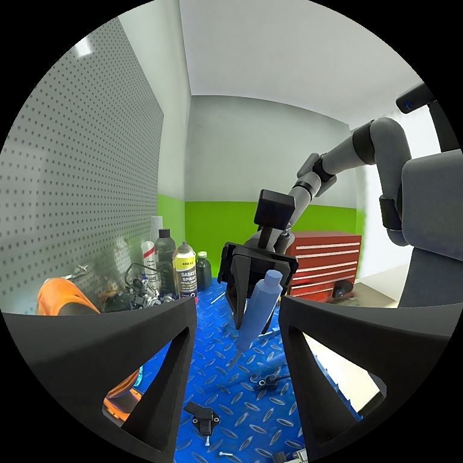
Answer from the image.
You point straight at point (278,380) after moving 8 cm right and 23 cm down.
For the TCP to aim directly at point (307,187), the required in-plane correction is 20 cm right and 11 cm up.
The gripper's remaining advance to be level with the blue screwdriver at (262,290) is 4 cm.
Point (351,143) sits 39 cm from the gripper's fingertips.
